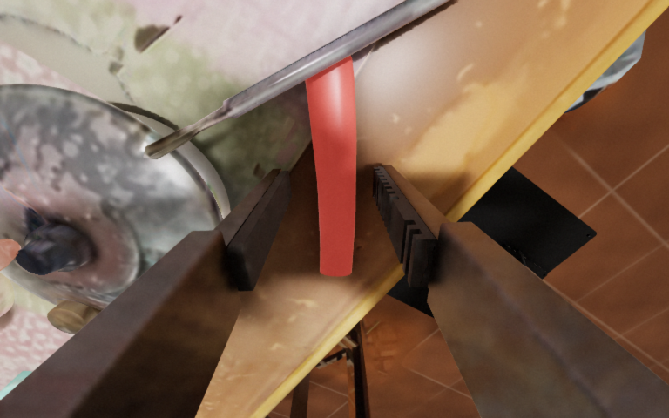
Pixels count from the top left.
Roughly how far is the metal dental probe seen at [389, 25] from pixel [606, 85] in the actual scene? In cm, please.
77 centimetres.
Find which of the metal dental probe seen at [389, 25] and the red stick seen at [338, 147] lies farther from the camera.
The red stick.
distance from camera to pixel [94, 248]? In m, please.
0.08 metres.
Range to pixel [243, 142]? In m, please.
0.10 metres.
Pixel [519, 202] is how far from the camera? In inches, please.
25 inches.
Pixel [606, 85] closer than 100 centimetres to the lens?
Yes.
